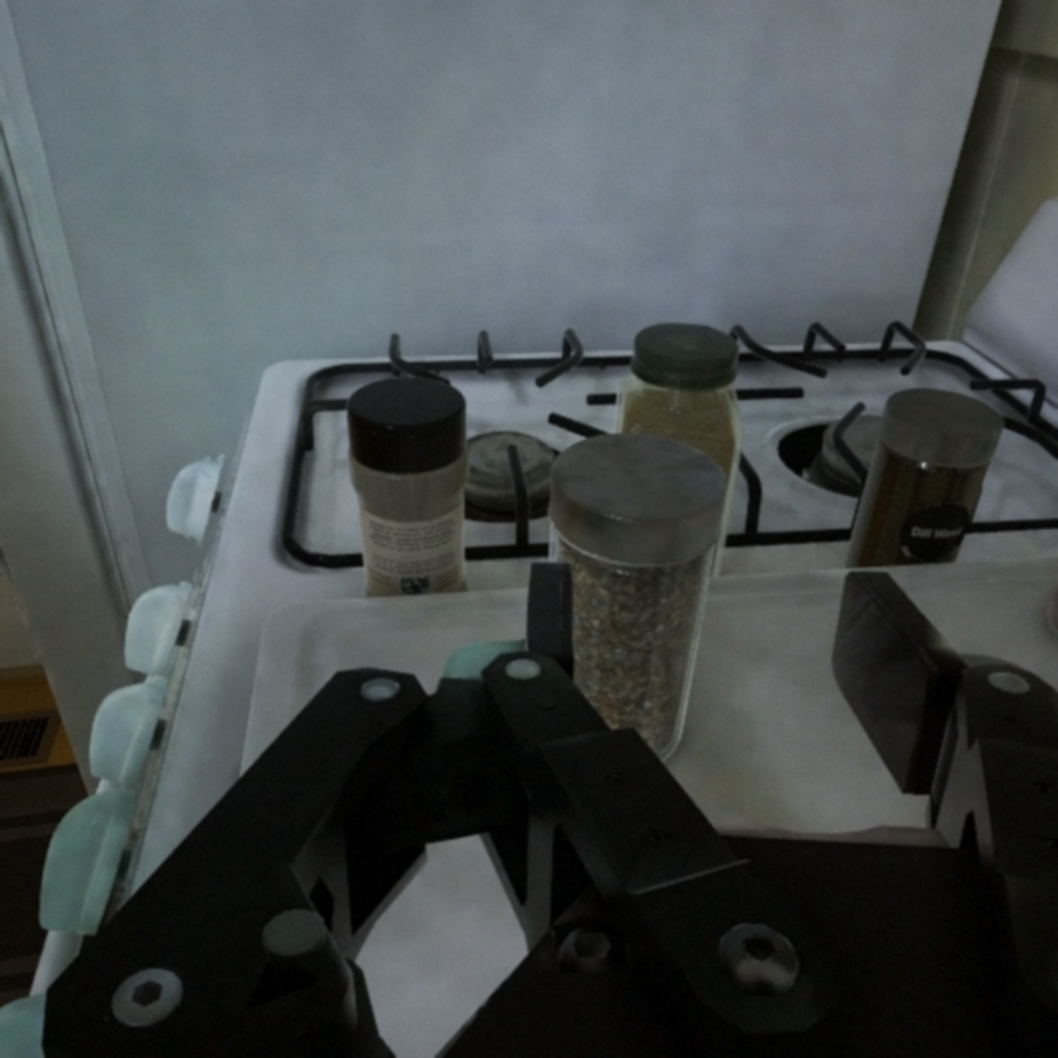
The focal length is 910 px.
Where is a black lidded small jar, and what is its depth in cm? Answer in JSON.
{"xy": [400, 508], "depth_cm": 33.3}
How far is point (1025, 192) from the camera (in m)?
0.705
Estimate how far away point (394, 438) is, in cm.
31.8
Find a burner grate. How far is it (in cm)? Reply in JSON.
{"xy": [308, 397], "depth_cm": 56.3}
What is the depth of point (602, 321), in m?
0.687
